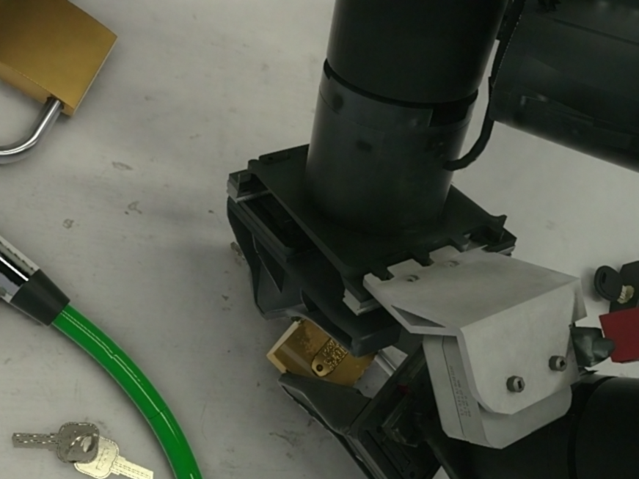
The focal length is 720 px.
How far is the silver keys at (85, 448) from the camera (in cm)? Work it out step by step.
Physical span ≈ 2.3 cm
Edges: (77, 470), (95, 425)
Apparent span = √((95 - 77)² + (470 - 425)²) = 48 px
Depth = focal length × physical span / apparent span = 720 × 2.3 / 48 = 34.5 cm
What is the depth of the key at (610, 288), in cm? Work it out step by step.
Physical span ≈ 2.6 cm
Edges: (610, 266), (610, 301)
Apparent span = 301 - 266 = 35 px
Depth = focal length × physical span / apparent span = 720 × 2.6 / 35 = 53.5 cm
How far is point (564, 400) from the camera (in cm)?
25.2
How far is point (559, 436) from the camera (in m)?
0.280
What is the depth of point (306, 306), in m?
0.305
